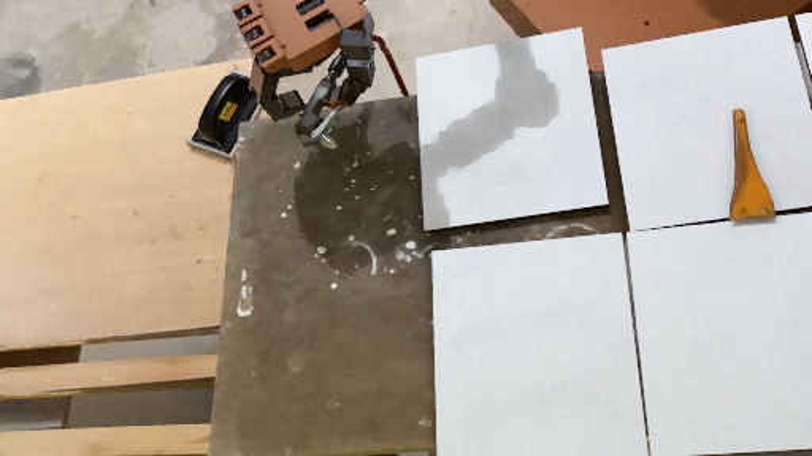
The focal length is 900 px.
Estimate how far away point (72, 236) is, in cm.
172.7
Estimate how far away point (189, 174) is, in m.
1.714
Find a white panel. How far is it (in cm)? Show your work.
Location: (532, 163)
Edge pixels: (420, 143), (595, 117)
Span in pixels = √((595 - 420)² + (143 - 117)²) = 177 px
True span ≈ 25.2 cm
Distance from the camera = focal length · true span / span in pixels = 900 · 25.2 / 177 = 128.1 cm
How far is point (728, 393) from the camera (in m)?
1.058
